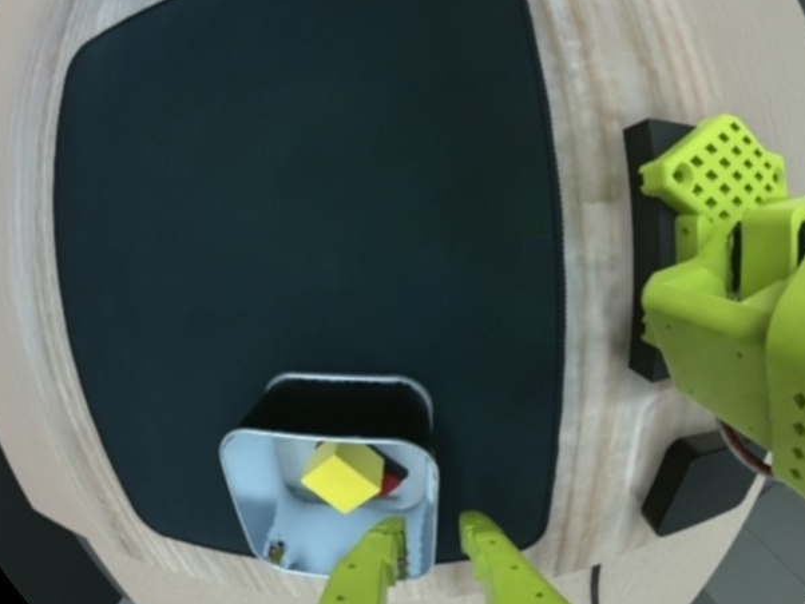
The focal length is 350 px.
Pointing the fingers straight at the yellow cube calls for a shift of 2.7 cm left and 0.6 cm up.
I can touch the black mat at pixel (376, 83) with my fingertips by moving 1.3 cm left, 13.2 cm up and 4.5 cm forward.
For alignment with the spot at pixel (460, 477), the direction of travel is right.
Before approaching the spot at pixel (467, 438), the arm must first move 2.0 cm right and 0.0 cm up.
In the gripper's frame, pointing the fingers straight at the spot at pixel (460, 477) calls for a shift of 1.9 cm right and 2.0 cm down.
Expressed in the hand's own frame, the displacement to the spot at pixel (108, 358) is 14.6 cm left, 2.5 cm up and 3.9 cm forward.
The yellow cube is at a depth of 9.5 cm.
